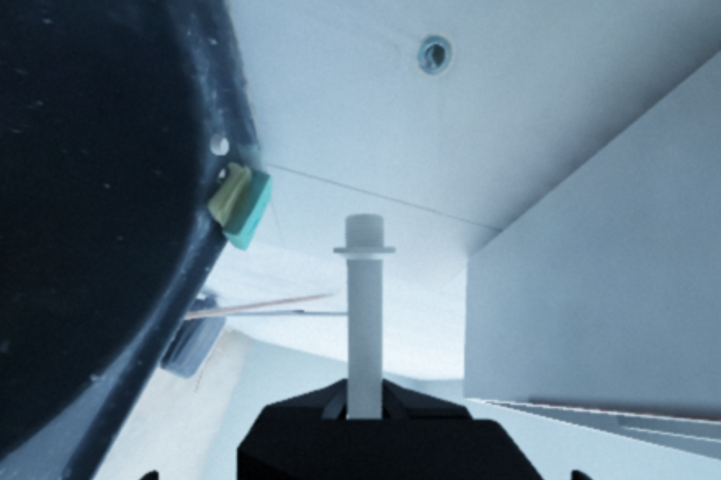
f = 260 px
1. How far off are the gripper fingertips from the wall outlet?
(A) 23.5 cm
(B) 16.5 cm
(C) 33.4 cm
C
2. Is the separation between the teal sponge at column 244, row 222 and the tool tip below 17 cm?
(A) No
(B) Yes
A
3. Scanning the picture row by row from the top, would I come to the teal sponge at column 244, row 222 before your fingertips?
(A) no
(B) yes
B
